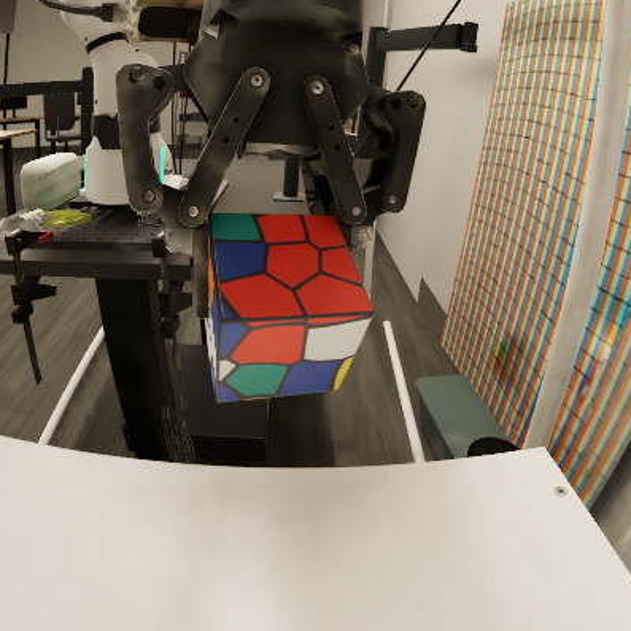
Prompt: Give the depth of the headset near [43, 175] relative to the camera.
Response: 27.0 inches

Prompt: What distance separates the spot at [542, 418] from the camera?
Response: 19.4 inches

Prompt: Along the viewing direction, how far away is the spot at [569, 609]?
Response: 4.9 inches

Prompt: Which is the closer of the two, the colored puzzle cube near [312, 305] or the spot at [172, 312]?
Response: The colored puzzle cube near [312, 305]

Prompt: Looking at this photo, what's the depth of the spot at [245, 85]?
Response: 6.1 inches

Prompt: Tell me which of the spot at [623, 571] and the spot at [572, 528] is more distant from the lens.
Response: The spot at [572, 528]

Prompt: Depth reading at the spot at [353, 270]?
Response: 6.8 inches

